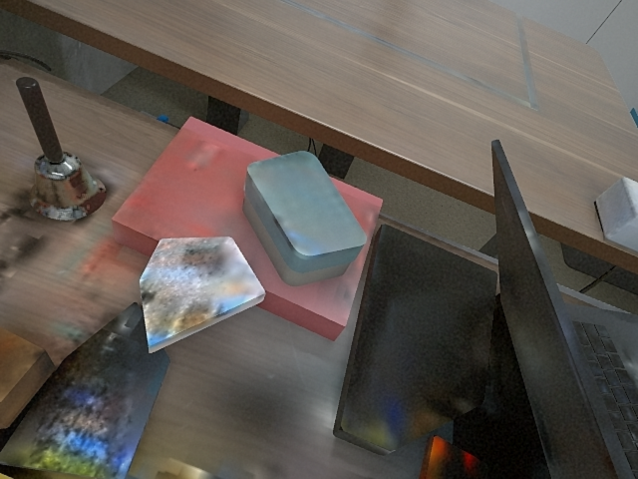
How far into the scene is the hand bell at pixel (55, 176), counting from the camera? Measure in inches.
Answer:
13.2 in.
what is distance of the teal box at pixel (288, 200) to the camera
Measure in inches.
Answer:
13.4 in.
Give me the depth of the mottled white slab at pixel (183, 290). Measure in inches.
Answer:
12.0 in.
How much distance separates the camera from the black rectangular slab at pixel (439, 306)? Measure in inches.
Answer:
15.7 in.
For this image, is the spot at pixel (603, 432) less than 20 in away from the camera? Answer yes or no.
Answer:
Yes.
